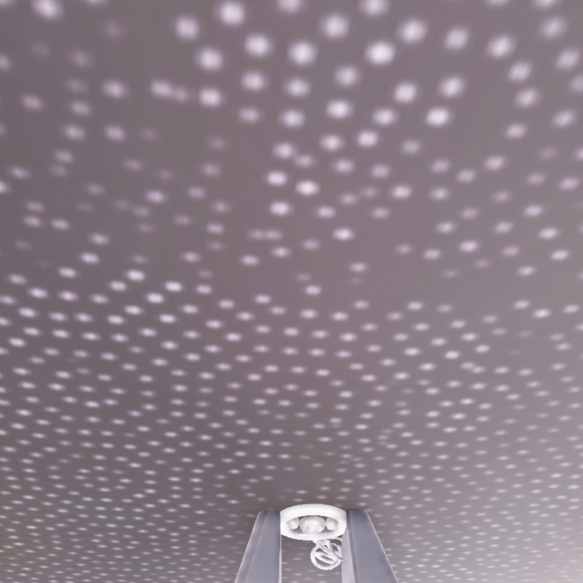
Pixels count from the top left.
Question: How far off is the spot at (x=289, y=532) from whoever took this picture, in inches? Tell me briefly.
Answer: 4.2 inches, roughly.

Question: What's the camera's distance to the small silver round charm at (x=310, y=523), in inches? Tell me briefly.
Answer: It's 4.1 inches away.

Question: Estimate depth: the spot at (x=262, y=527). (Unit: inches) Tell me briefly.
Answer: It's 3.9 inches away.

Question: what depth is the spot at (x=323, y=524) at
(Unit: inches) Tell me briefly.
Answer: Roughly 4.1 inches from the viewpoint.

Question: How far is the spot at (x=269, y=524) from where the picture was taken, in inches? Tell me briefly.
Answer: Around 3.9 inches.

